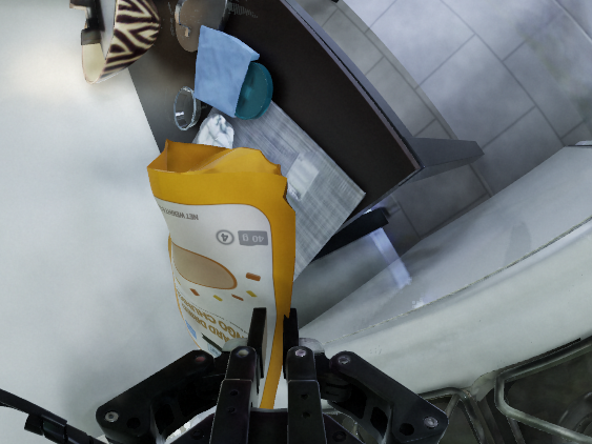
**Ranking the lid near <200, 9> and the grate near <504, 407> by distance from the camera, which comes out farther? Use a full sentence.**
Seen from the camera, of the lid near <200, 9> and the grate near <504, 407> the further one is the lid.

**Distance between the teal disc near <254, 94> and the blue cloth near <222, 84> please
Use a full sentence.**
The actual distance between the teal disc near <254, 94> and the blue cloth near <222, 84> is close to 8.5 cm.

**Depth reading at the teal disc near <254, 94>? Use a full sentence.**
The distance from the camera to the teal disc near <254, 94> is 51.8 cm.

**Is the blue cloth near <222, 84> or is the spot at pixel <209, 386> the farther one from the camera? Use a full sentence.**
For the blue cloth near <222, 84> versus the spot at pixel <209, 386>, the deeper object is the blue cloth near <222, 84>.

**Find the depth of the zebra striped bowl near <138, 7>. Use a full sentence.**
The range from the camera to the zebra striped bowl near <138, 7> is 58.2 cm.

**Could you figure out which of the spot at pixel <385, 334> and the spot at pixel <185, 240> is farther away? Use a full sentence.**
Between the spot at pixel <385, 334> and the spot at pixel <185, 240>, the greater distance from the camera belongs to the spot at pixel <385, 334>.

